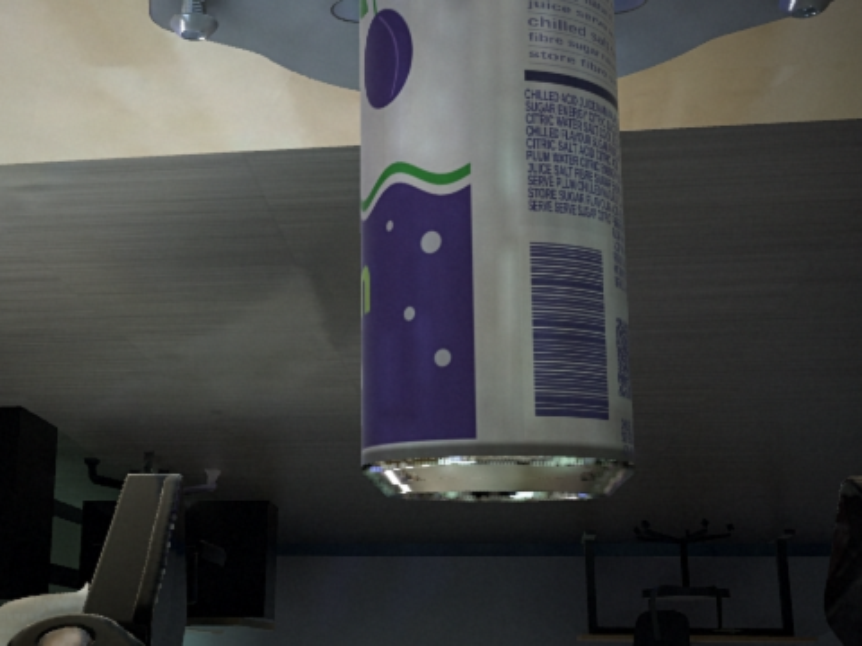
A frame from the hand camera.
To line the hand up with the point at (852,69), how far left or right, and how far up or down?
Right by 163 millimeters, then up by 31 millimeters.
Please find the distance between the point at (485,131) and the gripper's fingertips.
82 millimeters.
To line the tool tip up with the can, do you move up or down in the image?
Up.
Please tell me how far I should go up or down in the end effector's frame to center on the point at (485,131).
Up by 41 millimeters.
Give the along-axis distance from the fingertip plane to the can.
63 millimeters.
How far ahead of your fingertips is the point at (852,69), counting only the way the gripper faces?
270 millimeters.
